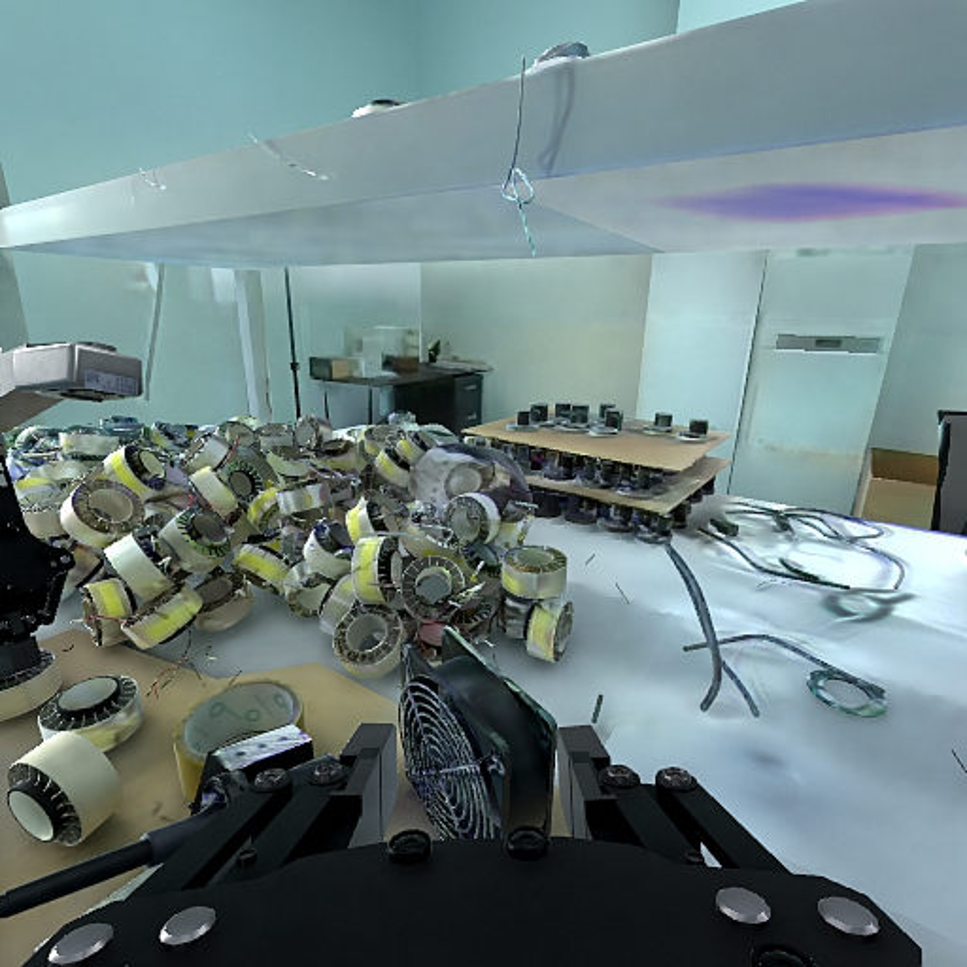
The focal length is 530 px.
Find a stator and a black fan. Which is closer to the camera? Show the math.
Stator: at (61, 801), depth: about 33.2 cm
Black fan: at (501, 745), depth: about 28.2 cm
Depths: 28.2 < 33.2
Closer: black fan
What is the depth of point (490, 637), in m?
0.589
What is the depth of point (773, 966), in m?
0.049
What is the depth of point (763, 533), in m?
0.888
